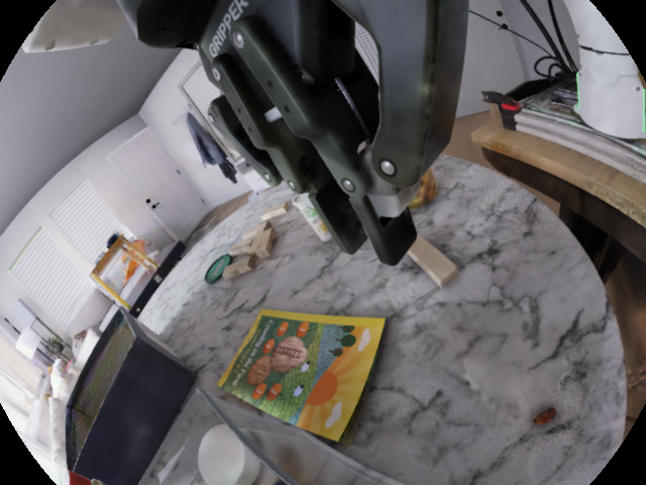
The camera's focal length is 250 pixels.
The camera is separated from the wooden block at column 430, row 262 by 24.9 centimeters.
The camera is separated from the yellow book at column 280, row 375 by 24.2 centimeters.
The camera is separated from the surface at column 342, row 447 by 16.6 centimeters.
